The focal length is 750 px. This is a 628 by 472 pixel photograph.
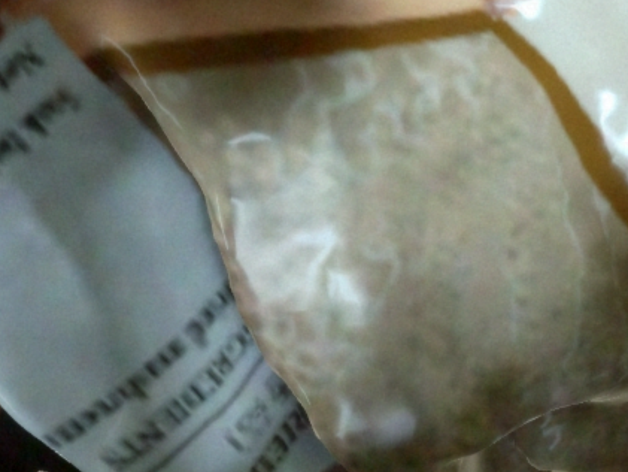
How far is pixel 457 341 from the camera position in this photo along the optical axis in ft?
0.182

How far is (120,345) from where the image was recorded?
0.048m

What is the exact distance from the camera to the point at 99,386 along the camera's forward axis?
0.156 feet

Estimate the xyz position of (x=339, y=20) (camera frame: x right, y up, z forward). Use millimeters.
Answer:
(2, 14, 49)

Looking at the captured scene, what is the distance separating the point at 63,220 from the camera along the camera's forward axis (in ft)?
0.149

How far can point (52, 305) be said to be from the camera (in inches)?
1.82

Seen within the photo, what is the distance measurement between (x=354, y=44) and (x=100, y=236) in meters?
0.021

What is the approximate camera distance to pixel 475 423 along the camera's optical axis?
57 millimetres

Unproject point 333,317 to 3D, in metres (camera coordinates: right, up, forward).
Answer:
(0.001, -0.006, 0.052)

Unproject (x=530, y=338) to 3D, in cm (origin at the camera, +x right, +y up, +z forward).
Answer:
(1.7, -0.8, 5.8)

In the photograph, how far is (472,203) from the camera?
55 mm

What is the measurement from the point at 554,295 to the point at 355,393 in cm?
1.8

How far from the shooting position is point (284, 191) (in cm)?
4.9

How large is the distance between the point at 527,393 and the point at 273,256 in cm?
2.4

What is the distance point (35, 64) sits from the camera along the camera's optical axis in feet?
0.143

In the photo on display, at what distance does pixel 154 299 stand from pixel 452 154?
0.023 meters
